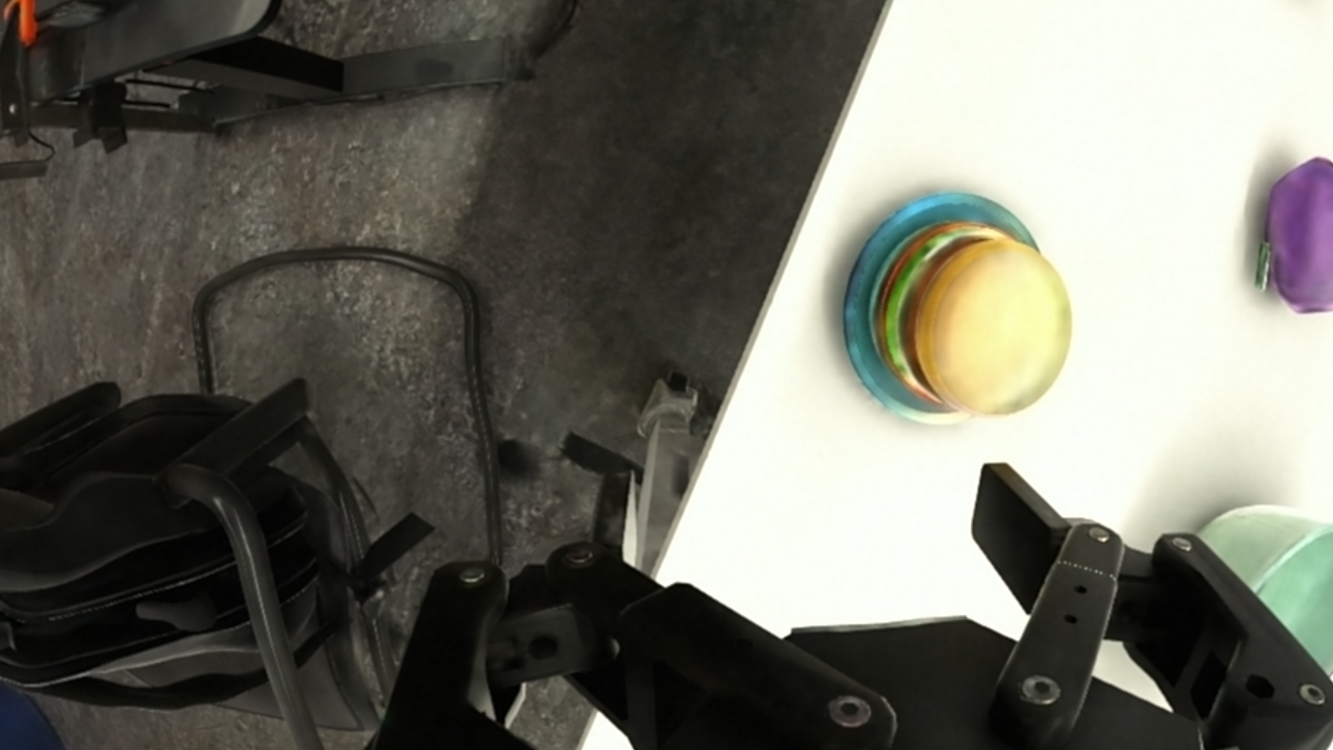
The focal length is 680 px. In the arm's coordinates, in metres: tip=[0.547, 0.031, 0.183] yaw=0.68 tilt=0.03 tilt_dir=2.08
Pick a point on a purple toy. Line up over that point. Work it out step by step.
Purple toy: pixel (1318, 243)
Spot straight below the gripper: (753, 366)
Offset right in the image: about 0.285 m
Offset up in the image: about 0.079 m
Image right, in the arm's axes = (cos(yaw), sin(yaw)) = (cos(0.68), sin(0.68)) = (0.778, 0.629)
Image up, in the arm's axes = (-sin(yaw), cos(yaw)) = (-0.629, 0.778)
Move = offset right * image right + offset up * image up = 0.285 * (0.778, 0.629) + 0.079 * (-0.629, 0.778) = (0.172, 0.241) m
Goal = tip + move = (0.547, 0.031) + (0.172, 0.241) = (0.719, 0.272) m
Distance to move = sqrt(0.172^2 + 0.241^2) = 0.296 m
Lined up to begin with (within 0.02 m)? 0.296 >= 0.02, so no
